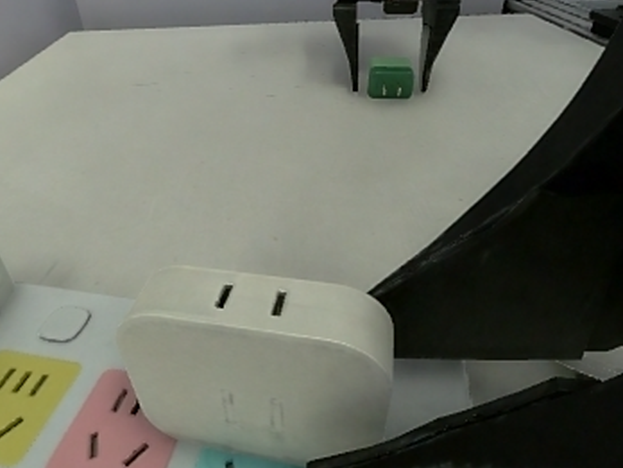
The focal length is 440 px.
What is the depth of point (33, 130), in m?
0.38
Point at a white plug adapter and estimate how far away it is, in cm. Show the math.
Pixel: (314, 363)
Edges: (118, 350), (391, 384)
Size in the image = √((391 − 118)² + (384 − 350)²) = 275 px
Real size ≈ 6.4 cm
Depth = focal length × real size / size in the image = 440 × 6.4 / 275 = 10.2 cm
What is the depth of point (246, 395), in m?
0.11
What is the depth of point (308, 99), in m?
0.42
